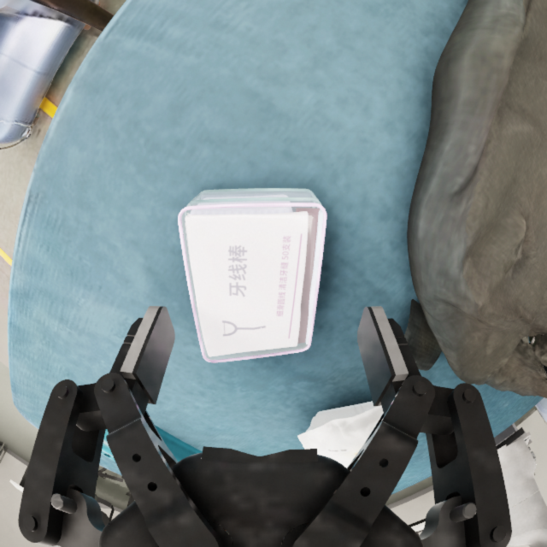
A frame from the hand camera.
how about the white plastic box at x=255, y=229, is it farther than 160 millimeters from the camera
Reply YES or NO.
NO.
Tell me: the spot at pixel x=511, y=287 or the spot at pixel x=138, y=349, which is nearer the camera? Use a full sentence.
Out of the spot at pixel x=511, y=287 and the spot at pixel x=138, y=349, closest to the camera is the spot at pixel x=138, y=349.
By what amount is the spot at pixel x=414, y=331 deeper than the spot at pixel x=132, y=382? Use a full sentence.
The distance from the camera to the spot at pixel x=414, y=331 minus the distance to the spot at pixel x=132, y=382 comes out to 93 millimeters.
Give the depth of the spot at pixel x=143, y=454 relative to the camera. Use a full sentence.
The range from the camera to the spot at pixel x=143, y=454 is 54 millimeters.
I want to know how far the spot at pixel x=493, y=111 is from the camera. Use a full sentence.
The spot at pixel x=493, y=111 sits 74 millimeters from the camera.
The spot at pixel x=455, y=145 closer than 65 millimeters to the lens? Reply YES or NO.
NO.
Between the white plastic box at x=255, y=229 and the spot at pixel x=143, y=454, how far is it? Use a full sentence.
A string stretched from the spot at pixel x=143, y=454 to the white plastic box at x=255, y=229 would measure 91 millimeters.
